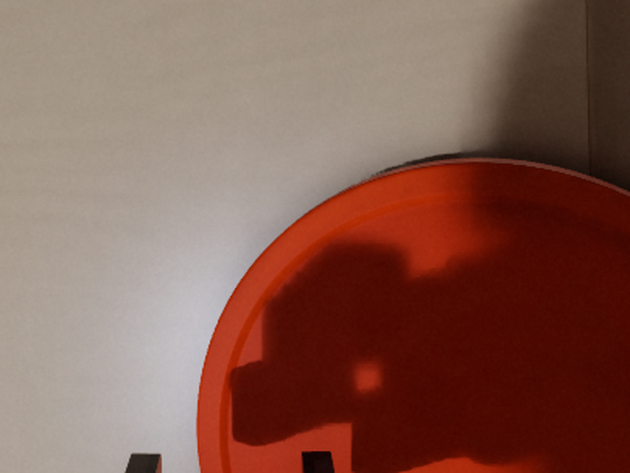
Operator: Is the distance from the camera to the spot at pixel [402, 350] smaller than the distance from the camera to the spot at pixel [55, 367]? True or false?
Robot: True.
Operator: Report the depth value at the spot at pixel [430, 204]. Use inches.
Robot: The z-distance from the camera to the spot at pixel [430, 204] is 8.0 inches.
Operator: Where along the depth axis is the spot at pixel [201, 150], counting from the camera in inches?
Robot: From where the picture was taken, the spot at pixel [201, 150] is about 8.9 inches away.
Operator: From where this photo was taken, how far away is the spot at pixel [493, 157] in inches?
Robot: Relative to the camera, the spot at pixel [493, 157] sits at a depth of 8.1 inches.
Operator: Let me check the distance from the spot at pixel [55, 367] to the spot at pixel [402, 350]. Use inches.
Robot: The distance separating the spot at pixel [55, 367] and the spot at pixel [402, 350] is roughly 4.5 inches.
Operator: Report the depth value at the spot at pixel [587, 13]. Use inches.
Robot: The spot at pixel [587, 13] appears at a camera distance of 7.7 inches.
